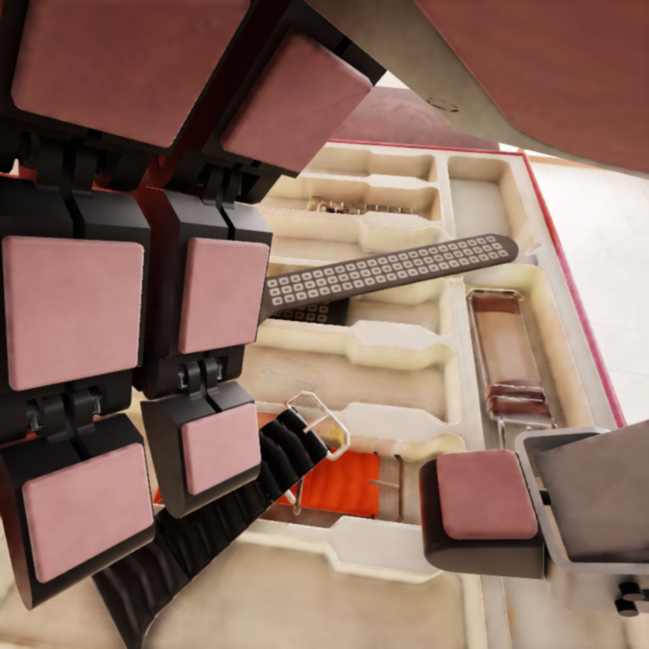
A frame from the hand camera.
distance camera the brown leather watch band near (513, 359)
185 mm

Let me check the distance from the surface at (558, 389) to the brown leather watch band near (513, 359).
24 mm

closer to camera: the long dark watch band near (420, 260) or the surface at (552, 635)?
The surface at (552, 635)

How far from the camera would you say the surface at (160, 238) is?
92 mm

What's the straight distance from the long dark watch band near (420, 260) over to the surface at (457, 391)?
78 mm

